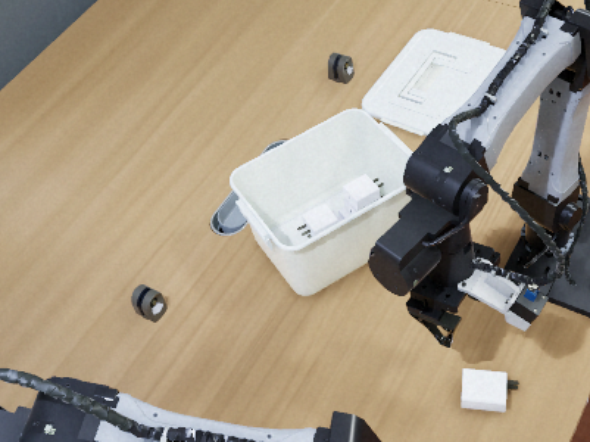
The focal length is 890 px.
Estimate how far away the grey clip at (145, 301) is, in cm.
140.5
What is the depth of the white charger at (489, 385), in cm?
114.1
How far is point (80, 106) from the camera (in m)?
1.721
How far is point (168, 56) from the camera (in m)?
1.779
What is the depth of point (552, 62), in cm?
96.2
